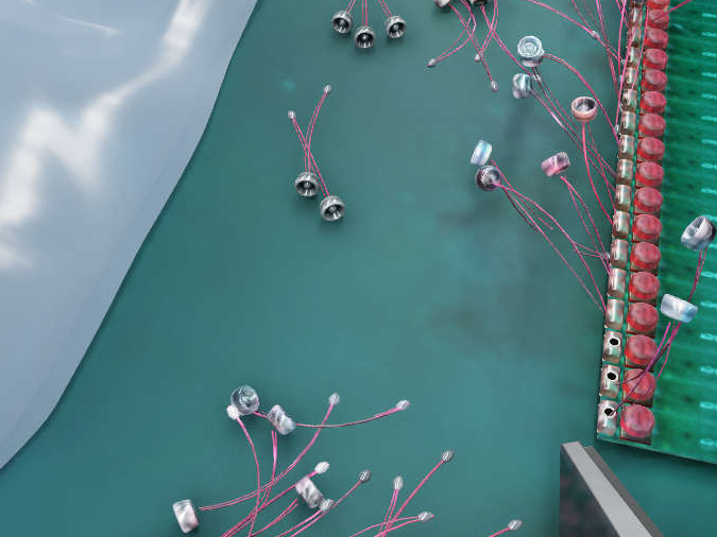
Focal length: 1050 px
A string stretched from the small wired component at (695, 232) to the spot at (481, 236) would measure 0.095 m.
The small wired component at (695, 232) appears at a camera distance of 0.221 m.
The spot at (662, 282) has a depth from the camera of 0.293 m.
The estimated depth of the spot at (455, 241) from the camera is 0.307 m.
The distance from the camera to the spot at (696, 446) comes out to 0.261 m.
